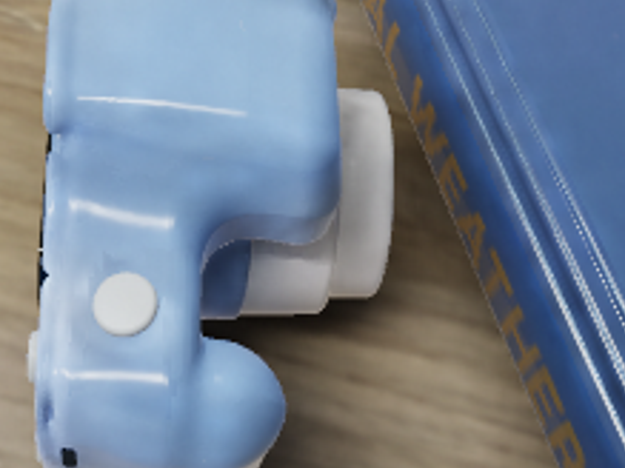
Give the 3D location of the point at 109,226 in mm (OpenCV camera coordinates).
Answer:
(-24, -1, 151)

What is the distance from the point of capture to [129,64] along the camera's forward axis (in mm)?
147

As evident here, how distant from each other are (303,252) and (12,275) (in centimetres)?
5.4

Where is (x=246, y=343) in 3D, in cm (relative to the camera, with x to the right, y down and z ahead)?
(-1.0, 1.7, 19.8)

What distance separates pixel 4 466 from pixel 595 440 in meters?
0.084

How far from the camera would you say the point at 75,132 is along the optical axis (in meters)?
0.148

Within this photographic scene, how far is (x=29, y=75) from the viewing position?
21.3 centimetres

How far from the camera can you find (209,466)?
5.87 inches

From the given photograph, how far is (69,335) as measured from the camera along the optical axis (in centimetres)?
14.6

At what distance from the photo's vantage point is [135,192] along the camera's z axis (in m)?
0.151

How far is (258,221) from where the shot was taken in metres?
0.158

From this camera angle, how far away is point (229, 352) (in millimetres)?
151

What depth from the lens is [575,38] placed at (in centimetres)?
19.4

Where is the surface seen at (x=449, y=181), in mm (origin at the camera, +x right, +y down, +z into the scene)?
(20, -8, 196)
